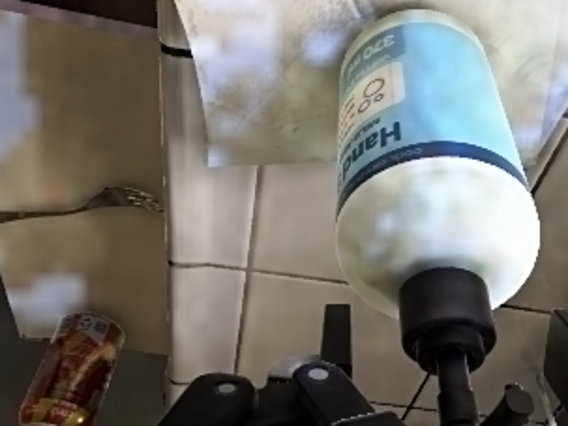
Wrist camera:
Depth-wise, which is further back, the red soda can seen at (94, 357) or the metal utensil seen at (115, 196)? red soda can
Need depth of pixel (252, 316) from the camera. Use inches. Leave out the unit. 16.4
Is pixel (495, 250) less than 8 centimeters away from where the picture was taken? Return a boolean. False
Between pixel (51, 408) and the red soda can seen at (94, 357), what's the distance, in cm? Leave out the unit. 6.0
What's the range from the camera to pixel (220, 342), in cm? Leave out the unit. 44.2
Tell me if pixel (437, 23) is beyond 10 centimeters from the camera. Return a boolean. True
